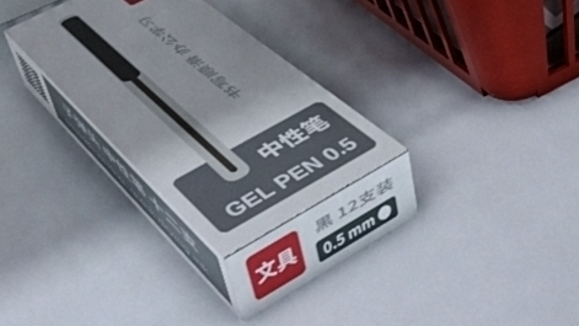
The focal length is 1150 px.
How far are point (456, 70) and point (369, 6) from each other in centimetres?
5.0

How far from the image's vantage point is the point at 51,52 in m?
0.36

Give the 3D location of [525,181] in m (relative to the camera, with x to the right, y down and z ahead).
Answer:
(0.063, 0.005, 0.305)

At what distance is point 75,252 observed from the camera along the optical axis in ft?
1.04

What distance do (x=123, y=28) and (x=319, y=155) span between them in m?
0.10

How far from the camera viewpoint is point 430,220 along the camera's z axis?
0.30m

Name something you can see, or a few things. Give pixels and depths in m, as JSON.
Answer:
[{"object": "small white box", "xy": [176, 122], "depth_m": 0.316}]

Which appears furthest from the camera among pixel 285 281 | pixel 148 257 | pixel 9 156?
pixel 9 156

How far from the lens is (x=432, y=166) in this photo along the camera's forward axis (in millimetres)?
317

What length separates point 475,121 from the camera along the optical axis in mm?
329

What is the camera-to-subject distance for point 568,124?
32.0 cm

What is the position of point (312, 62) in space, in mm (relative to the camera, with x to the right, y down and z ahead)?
(7, -32, 366)

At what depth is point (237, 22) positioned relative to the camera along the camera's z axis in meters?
0.39

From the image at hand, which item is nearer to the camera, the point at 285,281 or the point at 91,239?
the point at 285,281

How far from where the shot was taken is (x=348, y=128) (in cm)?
29.9

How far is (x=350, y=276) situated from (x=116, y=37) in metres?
0.12

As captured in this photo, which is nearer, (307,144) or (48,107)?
(307,144)

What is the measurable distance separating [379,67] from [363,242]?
8.1 centimetres
